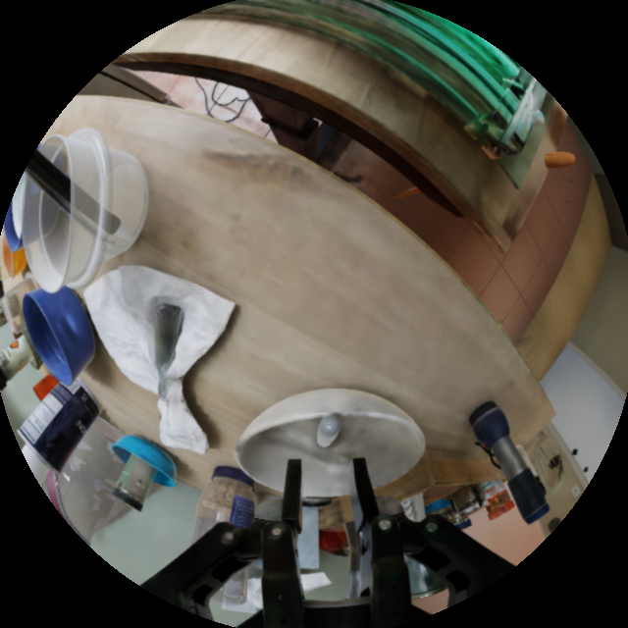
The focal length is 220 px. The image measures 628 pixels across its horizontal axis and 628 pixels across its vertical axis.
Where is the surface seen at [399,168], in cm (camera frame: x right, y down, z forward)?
(9.7, -16.4, 20.1)

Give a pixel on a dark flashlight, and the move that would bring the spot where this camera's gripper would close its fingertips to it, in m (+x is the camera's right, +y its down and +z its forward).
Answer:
(490, 429), offset (0.177, 0.036, 0.058)

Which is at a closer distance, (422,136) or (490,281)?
(422,136)

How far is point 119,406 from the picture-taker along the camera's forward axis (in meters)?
0.200

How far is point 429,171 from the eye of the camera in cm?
14.7

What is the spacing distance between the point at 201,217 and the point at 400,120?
16.7cm

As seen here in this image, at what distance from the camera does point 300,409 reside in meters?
0.114

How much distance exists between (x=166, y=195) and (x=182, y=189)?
13 mm

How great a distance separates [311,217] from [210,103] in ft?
4.003

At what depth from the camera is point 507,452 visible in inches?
5.09

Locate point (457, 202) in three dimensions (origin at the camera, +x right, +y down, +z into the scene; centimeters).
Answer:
(13.5, -10.5, 16.1)

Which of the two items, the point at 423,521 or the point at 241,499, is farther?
the point at 241,499

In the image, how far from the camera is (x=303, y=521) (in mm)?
259

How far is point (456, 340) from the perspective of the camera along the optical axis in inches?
5.88

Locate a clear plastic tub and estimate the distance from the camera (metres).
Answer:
(124, 189), 0.074 metres

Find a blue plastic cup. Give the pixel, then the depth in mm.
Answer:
[66,313], 110 mm

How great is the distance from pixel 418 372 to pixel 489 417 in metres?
0.121

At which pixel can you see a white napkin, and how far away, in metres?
(128,320), 0.141 metres

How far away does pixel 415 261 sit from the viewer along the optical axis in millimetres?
125

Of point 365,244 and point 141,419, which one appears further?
point 141,419

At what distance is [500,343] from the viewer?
0.152 m
